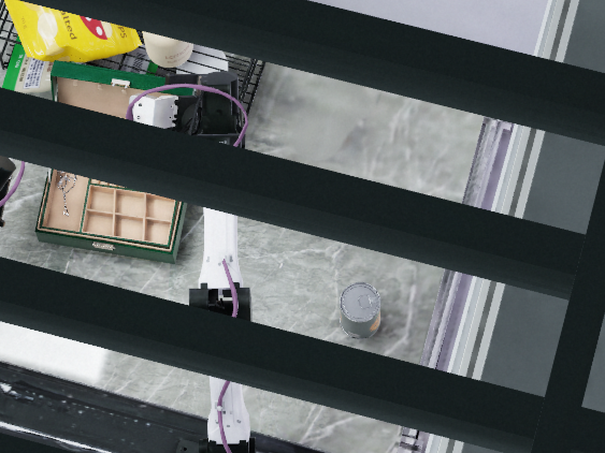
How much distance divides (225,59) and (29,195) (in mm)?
406

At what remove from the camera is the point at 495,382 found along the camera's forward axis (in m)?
5.091

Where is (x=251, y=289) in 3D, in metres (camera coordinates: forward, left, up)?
(4.365, 0.083, -0.103)

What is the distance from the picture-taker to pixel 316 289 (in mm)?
4363

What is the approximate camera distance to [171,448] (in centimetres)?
428.6

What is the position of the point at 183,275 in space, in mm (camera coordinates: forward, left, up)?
(4375, 196, -81)

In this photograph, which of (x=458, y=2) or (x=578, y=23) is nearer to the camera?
(x=458, y=2)

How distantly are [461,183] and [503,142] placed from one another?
0.377 ft

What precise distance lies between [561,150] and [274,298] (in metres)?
1.065

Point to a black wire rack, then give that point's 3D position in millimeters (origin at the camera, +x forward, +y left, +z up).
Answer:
(244, 89), at (4320, 94, 223)

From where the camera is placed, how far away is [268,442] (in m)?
4.300

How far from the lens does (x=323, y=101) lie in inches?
175.61

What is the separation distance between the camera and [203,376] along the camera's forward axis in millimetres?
4323

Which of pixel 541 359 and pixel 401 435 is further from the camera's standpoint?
pixel 541 359

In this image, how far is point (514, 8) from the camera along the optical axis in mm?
4237

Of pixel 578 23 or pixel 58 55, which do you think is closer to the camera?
pixel 58 55

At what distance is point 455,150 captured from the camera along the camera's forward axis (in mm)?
4430

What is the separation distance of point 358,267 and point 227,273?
513 mm
